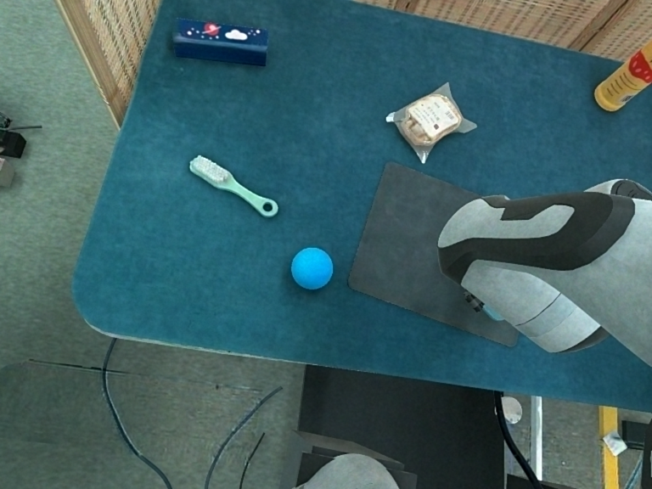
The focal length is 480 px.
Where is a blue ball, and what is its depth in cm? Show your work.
Position in the image: (309, 261)
Edges: (311, 247), (311, 289)
Apparent size = 289 - 247 = 42 px
Physical size: about 6.3 cm
Distance = focal length * physical size / apparent size = 480 * 6.3 / 42 = 72.0 cm
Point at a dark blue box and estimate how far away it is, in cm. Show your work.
Position in the image: (195, 33)
Edges: (171, 36), (267, 48)
Apparent size = sqrt((267 - 171)^2 + (48 - 36)^2) = 97 px
Physical size: about 16.1 cm
Distance = focal length * physical size / apparent size = 480 * 16.1 / 97 = 79.7 cm
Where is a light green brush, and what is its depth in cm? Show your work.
Position in the image: (211, 172)
Edges: (192, 161), (276, 212)
Apparent size = sqrt((276 - 192)^2 + (212 - 161)^2) = 98 px
Physical size: about 15.9 cm
Distance = focal length * physical size / apparent size = 480 * 15.9 / 98 = 77.9 cm
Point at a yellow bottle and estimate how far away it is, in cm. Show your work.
Position in the image: (613, 92)
Edges: (620, 66), (640, 90)
Apparent size = sqrt((640 - 620)^2 + (90 - 66)^2) = 31 px
Physical size: about 5.8 cm
Distance = focal length * physical size / apparent size = 480 * 5.8 / 31 = 89.8 cm
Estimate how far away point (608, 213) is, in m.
0.29
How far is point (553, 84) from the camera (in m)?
0.97
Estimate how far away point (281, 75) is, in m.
0.88
